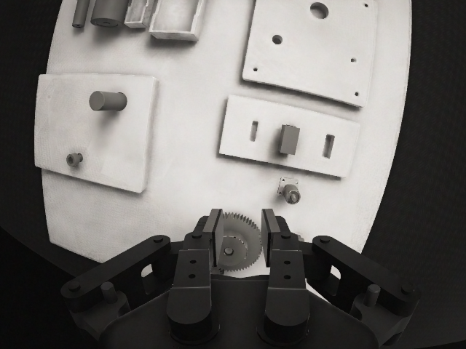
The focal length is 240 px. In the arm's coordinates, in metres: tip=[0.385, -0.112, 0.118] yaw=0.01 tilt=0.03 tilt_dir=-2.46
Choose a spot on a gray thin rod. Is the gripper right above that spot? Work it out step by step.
Gray thin rod: pixel (80, 7)
Going straight down, the gripper lands at: (244, 192)
Error right in the image ≈ -0.163 m
Error up in the image ≈ 0.196 m
Image right, in the arm's axes = (cos(yaw), sin(yaw)) = (cos(0.01), sin(0.01)) = (1.000, 0.010)
Image up, in the arm's axes = (-sin(yaw), cos(yaw)) = (-0.010, 1.000)
Move = error right * image right + error up * image up = -0.163 * (1.000, 0.010) + 0.196 * (-0.010, 1.000) = (-0.165, 0.194) m
Goal = tip + move = (0.385, -0.112) + (-0.165, 0.194) = (0.220, 0.082) m
Distance to move = sqrt((-0.165)^2 + 0.194^2) = 0.255 m
Lined up (within 0.02 m)? 0.255 >= 0.02, so no
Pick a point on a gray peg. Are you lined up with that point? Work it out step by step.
Gray peg: pixel (109, 103)
Going straight down, the gripper lands at: (244, 192)
Error right in the image ≈ -0.103 m
Error up in the image ≈ 0.084 m
Image right, in the arm's axes = (cos(yaw), sin(yaw)) = (cos(0.01), sin(0.01)) = (1.000, 0.010)
Image up, in the arm's axes = (-sin(yaw), cos(yaw)) = (-0.010, 1.000)
Move = error right * image right + error up * image up = -0.103 * (1.000, 0.010) + 0.084 * (-0.010, 1.000) = (-0.104, 0.083) m
Goal = tip + move = (0.385, -0.112) + (-0.104, 0.083) = (0.281, -0.029) m
Distance to move = sqrt((-0.104)^2 + 0.083^2) = 0.133 m
Lined up (within 0.02 m)? 0.133 >= 0.02, so no
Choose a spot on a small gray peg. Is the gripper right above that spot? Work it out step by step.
Small gray peg: pixel (76, 159)
Going straight down, the gripper lands at: (244, 192)
Error right in the image ≈ -0.158 m
Error up in the image ≈ 0.038 m
Image right, in the arm's axes = (cos(yaw), sin(yaw)) = (cos(0.01), sin(0.01)) = (1.000, 0.010)
Image up, in the arm's axes = (-sin(yaw), cos(yaw)) = (-0.010, 1.000)
Move = error right * image right + error up * image up = -0.158 * (1.000, 0.010) + 0.038 * (-0.010, 1.000) = (-0.158, 0.036) m
Goal = tip + move = (0.385, -0.112) + (-0.158, 0.036) = (0.227, -0.076) m
Distance to move = sqrt((-0.158)^2 + 0.036^2) = 0.162 m
Lined up (within 0.02 m)? 0.162 >= 0.02, so no
